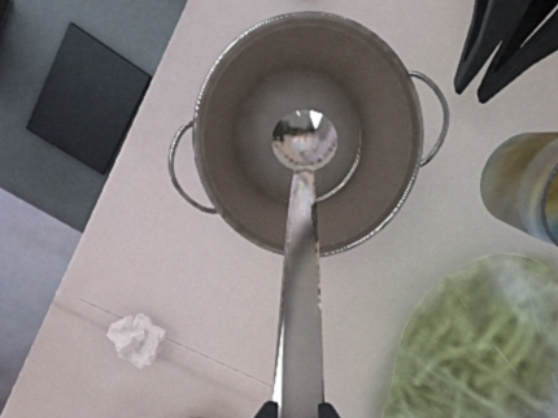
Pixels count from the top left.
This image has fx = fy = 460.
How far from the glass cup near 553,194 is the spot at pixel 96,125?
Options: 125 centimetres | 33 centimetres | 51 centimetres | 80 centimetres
80 centimetres
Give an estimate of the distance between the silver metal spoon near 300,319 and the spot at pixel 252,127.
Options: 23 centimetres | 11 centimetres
23 centimetres
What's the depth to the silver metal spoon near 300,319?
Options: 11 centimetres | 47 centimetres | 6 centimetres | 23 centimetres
11 centimetres
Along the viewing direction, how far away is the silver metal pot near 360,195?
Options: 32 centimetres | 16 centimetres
32 centimetres
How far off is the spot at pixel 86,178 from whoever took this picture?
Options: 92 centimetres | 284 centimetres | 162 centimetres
92 centimetres
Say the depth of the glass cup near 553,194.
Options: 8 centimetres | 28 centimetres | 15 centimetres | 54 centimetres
28 centimetres
